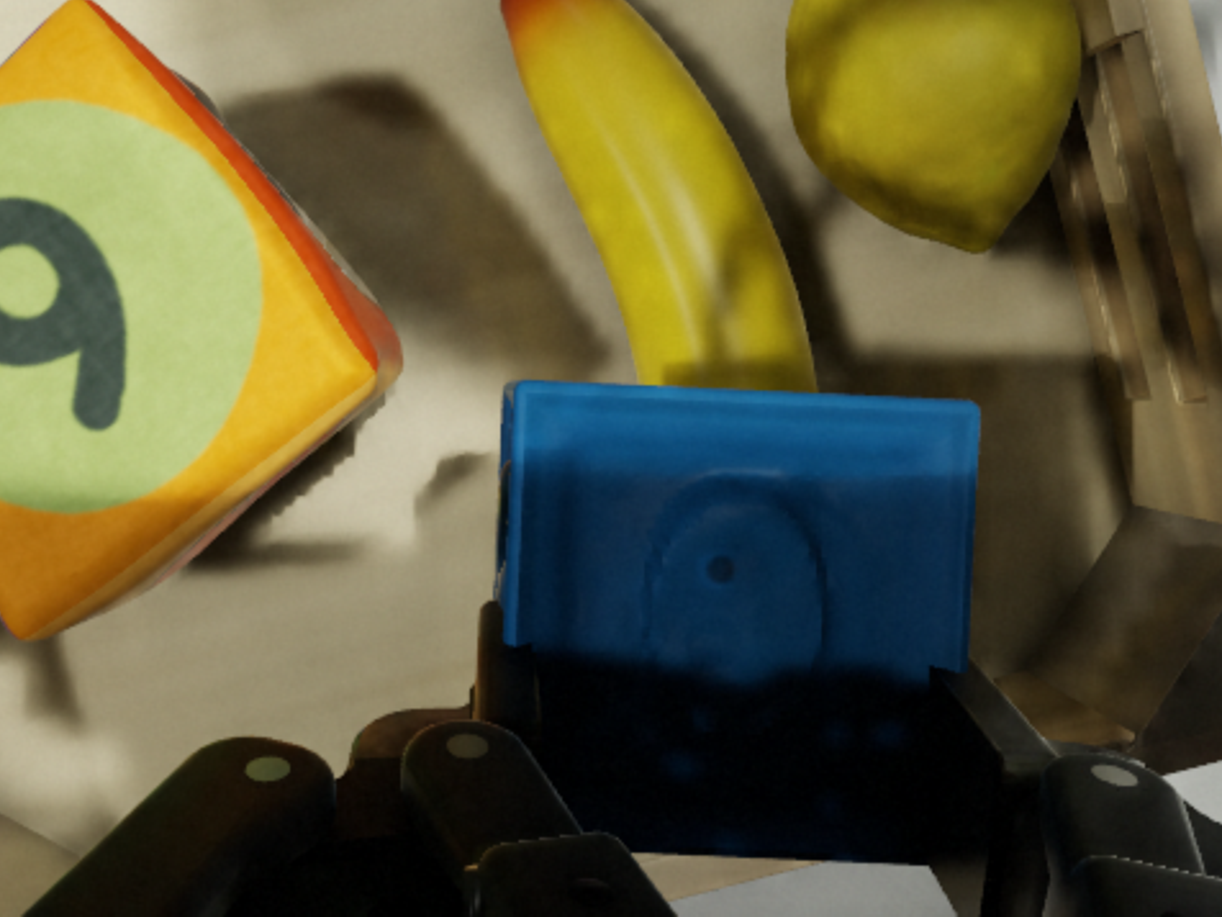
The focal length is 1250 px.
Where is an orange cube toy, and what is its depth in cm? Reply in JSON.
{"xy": [119, 263], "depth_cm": 20.0}
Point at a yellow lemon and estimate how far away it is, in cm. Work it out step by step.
Location: (902, 21)
Edges: (788, 18), (1070, 112)
Apparent size = sqrt((1070 - 788)^2 + (112 - 18)^2) = 297 px
Physical size ≈ 5.4 cm
Depth = focal length * physical size / apparent size = 1250 * 5.4 / 297 = 22.7 cm
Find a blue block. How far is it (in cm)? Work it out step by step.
Location: (712, 671)
Edges: (720, 857), (741, 390)
Apparent size = sqrt((741 - 720)^2 + (857 - 390)^2) = 467 px
Physical size ≈ 5.4 cm
Depth = focal length * physical size / apparent size = 1250 * 5.4 / 467 = 14.5 cm
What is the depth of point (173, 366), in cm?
20.0
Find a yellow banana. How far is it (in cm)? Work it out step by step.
Location: (689, 301)
Edges: (578, 208), (733, 147)
Apparent size = sqrt((733 - 578)^2 + (208 - 147)^2) = 167 px
Physical size ≈ 3.3 cm
Depth = focal length * physical size / apparent size = 1250 * 3.3 / 167 = 24.7 cm
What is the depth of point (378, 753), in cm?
12.8
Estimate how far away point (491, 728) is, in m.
0.121
